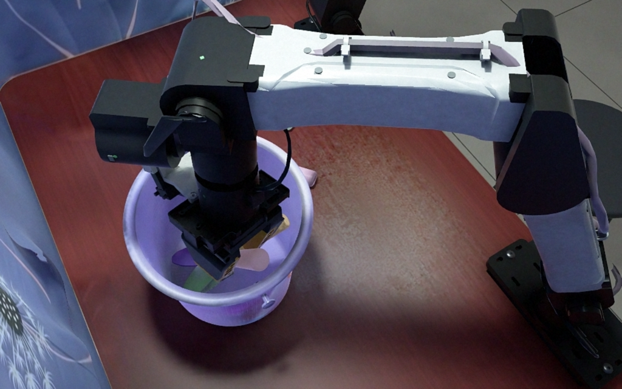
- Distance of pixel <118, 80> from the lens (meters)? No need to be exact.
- 0.43 metres.
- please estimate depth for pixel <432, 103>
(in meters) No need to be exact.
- 0.35 metres.
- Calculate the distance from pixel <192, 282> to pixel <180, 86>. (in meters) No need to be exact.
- 0.40 metres.
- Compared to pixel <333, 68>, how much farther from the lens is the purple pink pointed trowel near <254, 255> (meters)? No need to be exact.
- 0.19 metres.
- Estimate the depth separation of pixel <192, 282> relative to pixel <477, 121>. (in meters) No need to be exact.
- 0.34 metres.
